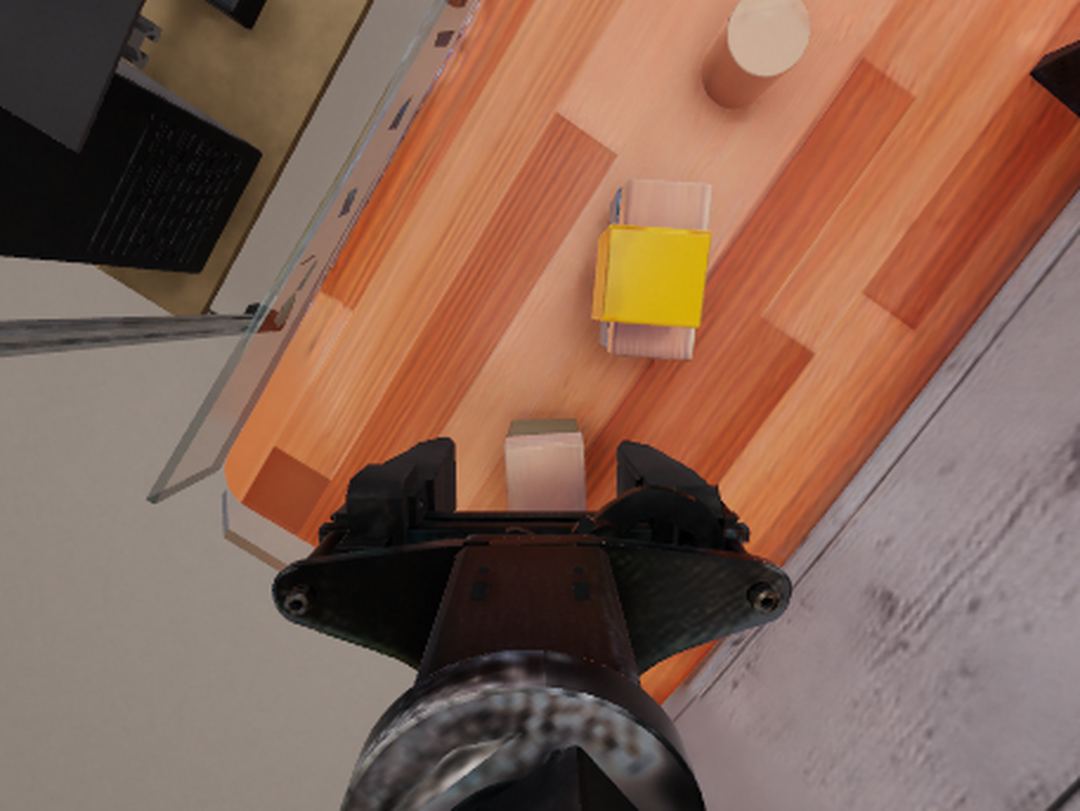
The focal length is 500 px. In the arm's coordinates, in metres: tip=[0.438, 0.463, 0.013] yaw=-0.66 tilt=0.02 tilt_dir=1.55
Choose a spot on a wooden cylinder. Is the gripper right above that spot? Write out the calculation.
Wooden cylinder: pixel (762, 31)
Where the gripper would land: (537, 455)
Gap right in the image ≈ 0.078 m
Gap up in the image ≈ 0.148 m
Image right, in the arm's axes = (cos(yaw), sin(yaw)) = (cos(-0.66), sin(-0.66)) = (0.790, -0.613)
Image up, in the arm's axes = (-sin(yaw), cos(yaw)) = (0.613, 0.790)
Move = gap right × image right + gap up × image up = 0.078 × (0.790, -0.613) + 0.148 × (0.613, 0.790) = (0.152, 0.069) m
Goal = tip + move = (0.438, 0.463) + (0.152, 0.069) = (0.590, 0.532) m
Distance to move = √(0.152² + 0.069²) = 0.167 m
Lined up (within 0.02 m)? 0.167 ≥ 0.02, so no
